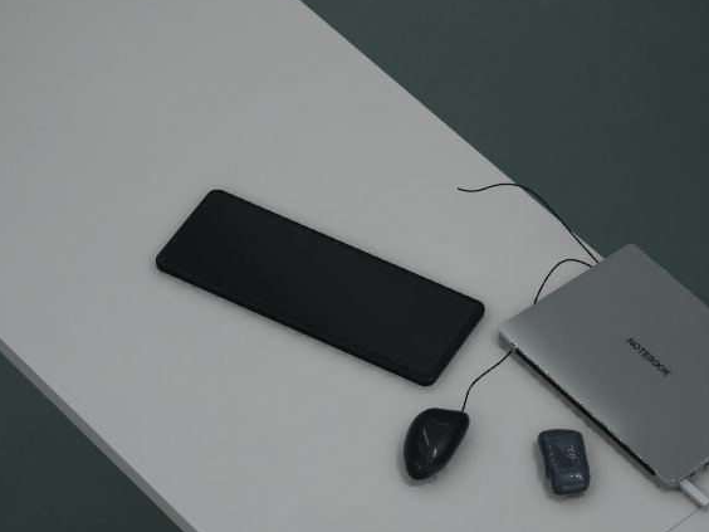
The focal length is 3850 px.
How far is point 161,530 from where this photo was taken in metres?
5.167

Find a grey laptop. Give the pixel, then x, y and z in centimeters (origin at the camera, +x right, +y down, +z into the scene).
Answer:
(653, 406), at (32.6, 15.4, 420.1)

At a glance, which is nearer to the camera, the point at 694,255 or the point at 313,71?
the point at 313,71

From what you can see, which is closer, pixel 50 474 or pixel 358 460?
pixel 358 460

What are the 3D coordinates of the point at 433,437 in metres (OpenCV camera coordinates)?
(0.085, 0.184, 4.147)

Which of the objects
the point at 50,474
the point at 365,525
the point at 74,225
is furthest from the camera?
the point at 50,474

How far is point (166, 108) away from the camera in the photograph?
452.0 cm

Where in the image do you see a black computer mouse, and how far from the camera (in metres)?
[429, 449], 4.137 metres

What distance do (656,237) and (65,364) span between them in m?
1.489

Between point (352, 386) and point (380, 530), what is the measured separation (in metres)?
0.201

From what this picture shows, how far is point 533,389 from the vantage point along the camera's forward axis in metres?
4.240

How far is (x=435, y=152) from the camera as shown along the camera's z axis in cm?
447.8

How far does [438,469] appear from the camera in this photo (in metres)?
4.142

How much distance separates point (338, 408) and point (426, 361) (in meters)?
0.113

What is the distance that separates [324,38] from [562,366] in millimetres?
590

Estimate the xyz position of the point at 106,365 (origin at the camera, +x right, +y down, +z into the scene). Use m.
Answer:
(-0.275, 0.110, 4.256)

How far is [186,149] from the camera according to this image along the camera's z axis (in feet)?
14.689

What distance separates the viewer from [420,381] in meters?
4.235

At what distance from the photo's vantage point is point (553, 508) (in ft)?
13.547

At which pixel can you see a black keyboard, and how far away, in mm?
(220, 240), 4366 mm
